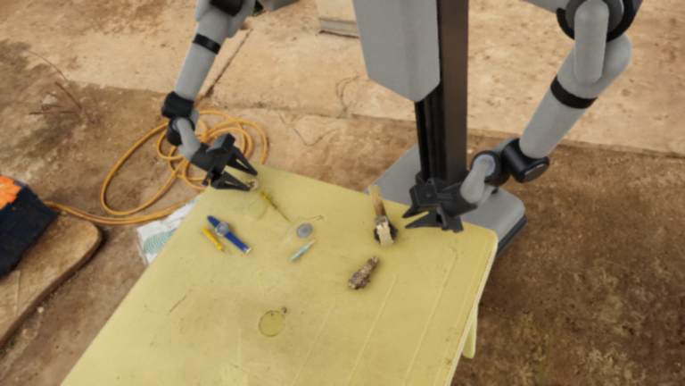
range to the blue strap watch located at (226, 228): 105.4 centimeters
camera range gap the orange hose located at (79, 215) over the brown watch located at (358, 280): 120.8 centimeters
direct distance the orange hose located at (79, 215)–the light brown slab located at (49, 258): 22.5 centimeters
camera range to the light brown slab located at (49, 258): 198.6 centimeters
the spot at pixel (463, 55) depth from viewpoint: 114.7 centimeters
